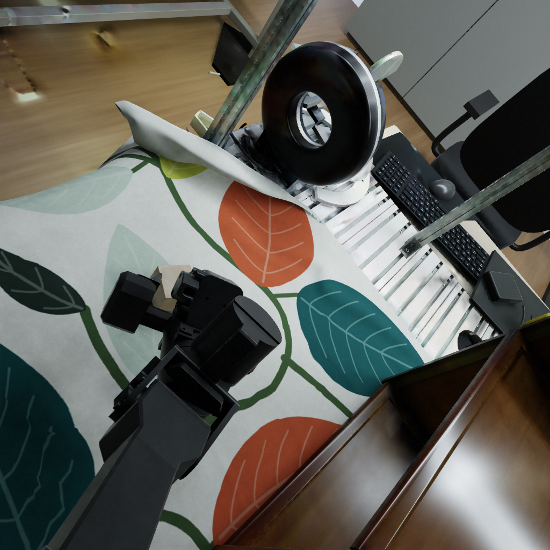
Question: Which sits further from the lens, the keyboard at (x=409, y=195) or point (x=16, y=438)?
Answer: The keyboard at (x=409, y=195)

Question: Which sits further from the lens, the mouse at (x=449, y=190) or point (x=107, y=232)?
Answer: The mouse at (x=449, y=190)

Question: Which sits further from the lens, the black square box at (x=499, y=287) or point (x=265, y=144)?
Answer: The black square box at (x=499, y=287)

